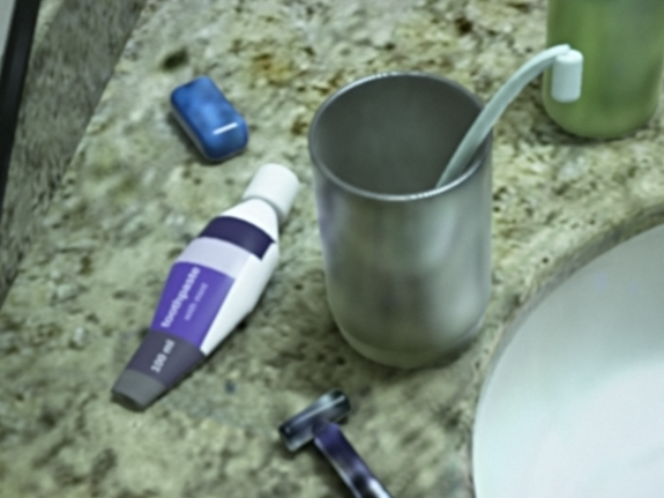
- Taking 0.3 m as the threshold, is point (320, 136) beyond it from the camera?
- Yes
- When you look at this photo, can you tell me which of the two, the toothbrush at pixel (572, 59) or point (10, 321), is positioned farther away from the camera that took it? Tell me briefly.
- Point (10, 321) is farther.
- Need depth of the razor at pixel (326, 411) from the camera. Tell me briefly.
- Somewhere near 0.570 m.
- How far from the razor at pixel (326, 411) is the grey metal cup at pixel (403, 299)? Tell me briefly.
- Roughly 0.060 m in a straight line.
